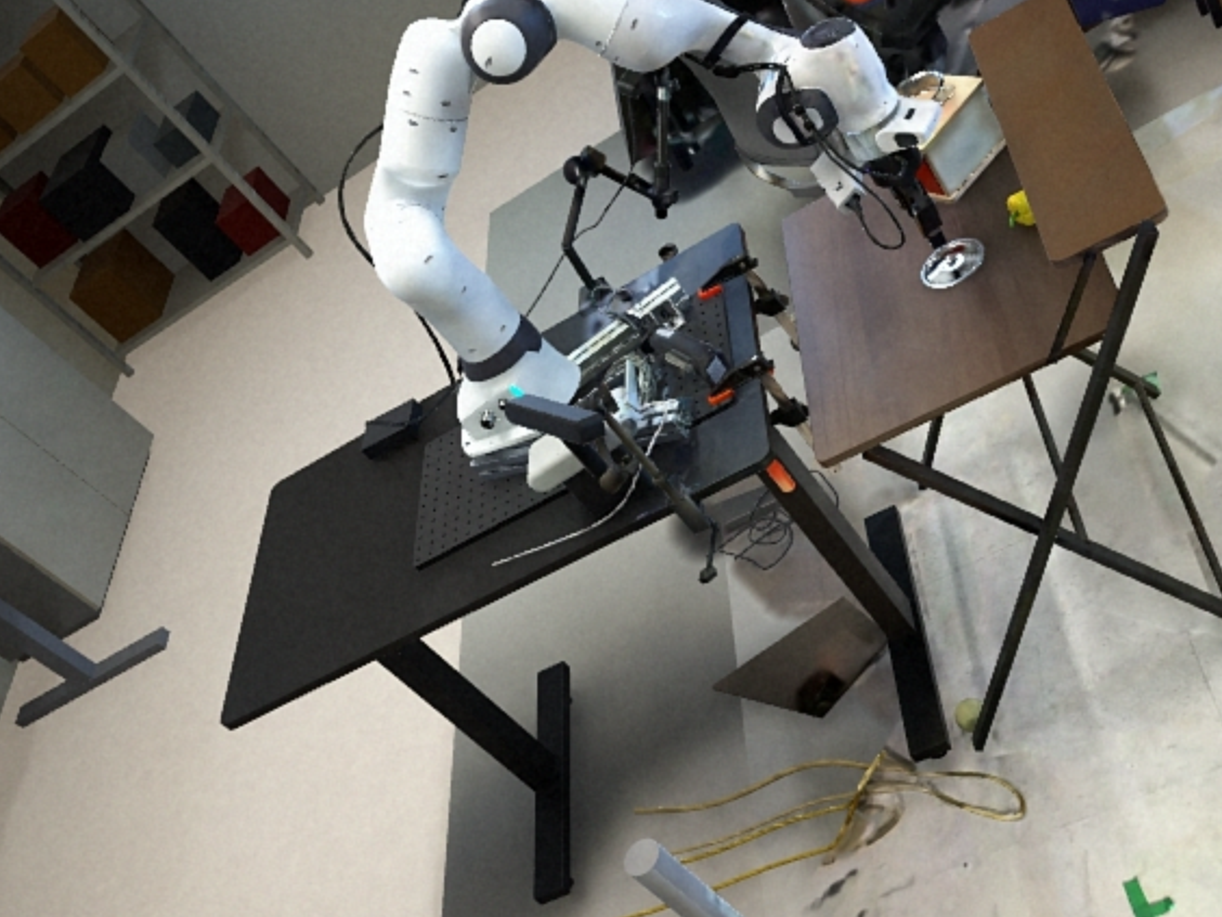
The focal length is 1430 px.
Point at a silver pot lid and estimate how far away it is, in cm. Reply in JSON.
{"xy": [963, 250], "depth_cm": 210.1}
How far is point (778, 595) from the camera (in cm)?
297.7
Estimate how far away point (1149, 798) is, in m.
2.232
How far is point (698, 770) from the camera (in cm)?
281.4
